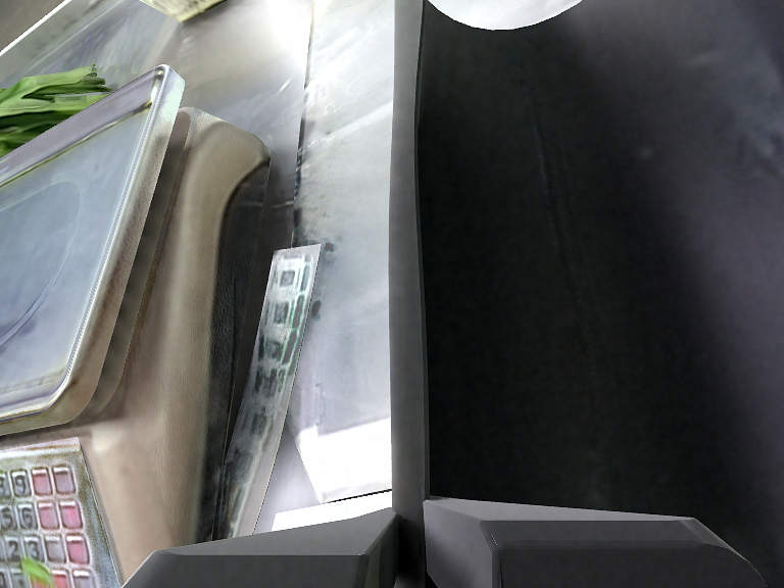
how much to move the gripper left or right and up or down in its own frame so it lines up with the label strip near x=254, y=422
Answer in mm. left: 85, then down: 34
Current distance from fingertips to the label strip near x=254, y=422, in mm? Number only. 226
